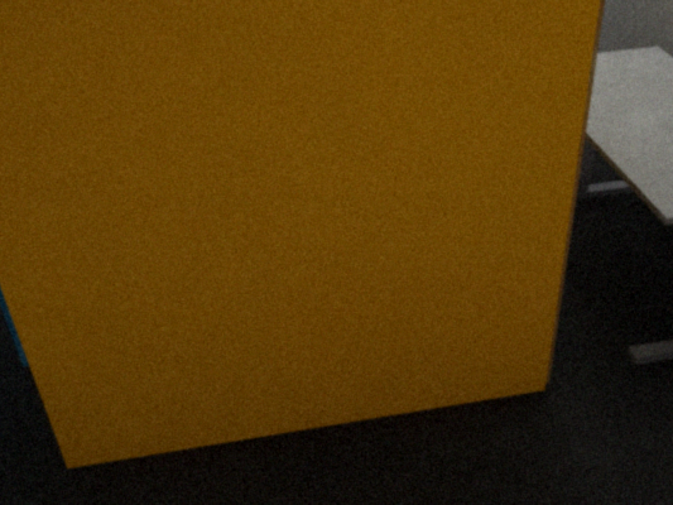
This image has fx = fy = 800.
### Estimate depth: point (496, 452). Answer in m. Roughly is fine. Answer in a sentence.
The depth is 2.8 m.

### Depth to point (578, 273), please. Answer in m. Roughly is fine. Tell me briefly.
Roughly 3.6 m from the viewpoint.

### Quick check: how far is point (599, 83) from point (356, 441)? Answer in m. Roughly is fine. Answer in a sentence.
The distance is about 1.9 m.

### Please report the distance between the lens and point (22, 499). Answer in m. Roughly is fine. Tell me briefly.
Roughly 2.7 m.

### what is distance of point (562, 368) to the camera
Answer in m. Roughly is fine. Tell me briefly.
Maybe 3.1 m.

### Now find how far point (578, 273) is from point (22, 499). Answer in m. Roughly is fine. Tell me briefly.
About 2.4 m.

### How far is point (599, 83) from where the picture was taken? Answer in m. Roughly is fine. Tell me briefly.
3.5 m.

### At what distance from the camera does point (586, 332) appear? Answer in m. Roughly is fine. Tell me briefly.
3.3 m, roughly.

